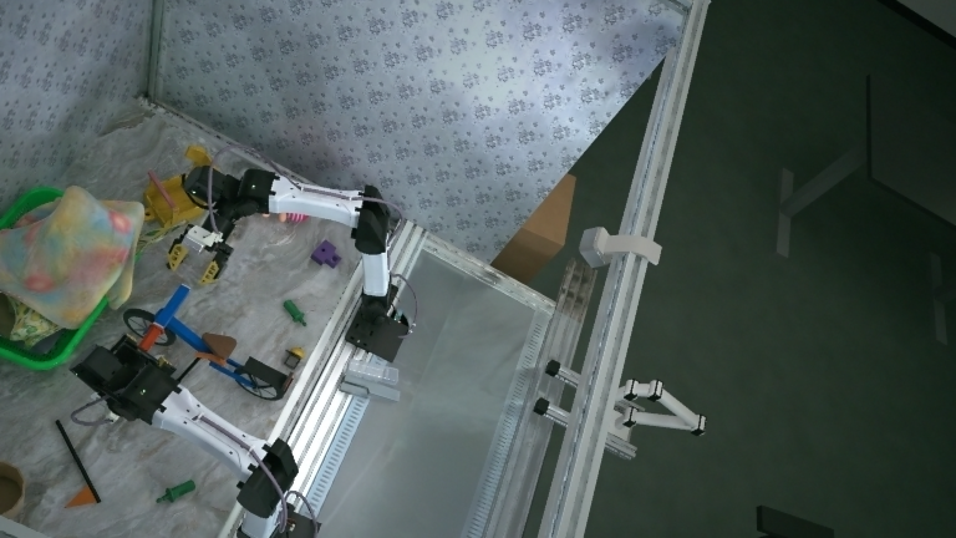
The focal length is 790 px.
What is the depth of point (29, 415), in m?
1.592
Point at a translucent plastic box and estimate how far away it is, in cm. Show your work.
Position in the image: (388, 376)
Edges: (347, 366), (398, 377)
Apparent size = √((398 - 347)² + (377 - 366)²) = 52 px
Real size ≈ 12.6 cm
Distance = focal length × real size / apparent size = 790 × 12.6 / 52 = 191.4 cm
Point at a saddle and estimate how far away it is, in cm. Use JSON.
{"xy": [227, 343], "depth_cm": 165.9}
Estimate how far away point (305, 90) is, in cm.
192.8
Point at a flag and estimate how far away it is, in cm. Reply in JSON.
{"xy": [90, 493], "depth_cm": 156.3}
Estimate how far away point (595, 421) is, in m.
0.918
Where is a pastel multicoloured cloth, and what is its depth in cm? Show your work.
Position in the image: (57, 277)
Edges: (54, 323), (78, 186)
Apparent size = √((78 - 54)² + (323 - 186)²) = 139 px
Real size ≈ 28.1 cm
Distance = focal length × real size / apparent size = 790 × 28.1 / 139 = 159.7 cm
